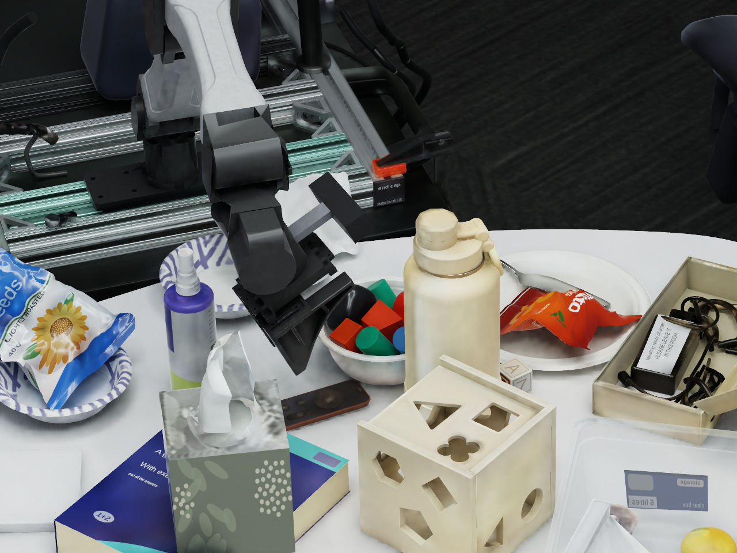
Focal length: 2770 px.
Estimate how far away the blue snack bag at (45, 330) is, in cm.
302.4
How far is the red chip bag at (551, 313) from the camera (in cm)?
307.8
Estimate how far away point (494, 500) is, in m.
2.658
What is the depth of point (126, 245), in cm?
315.2
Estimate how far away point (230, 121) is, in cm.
271.2
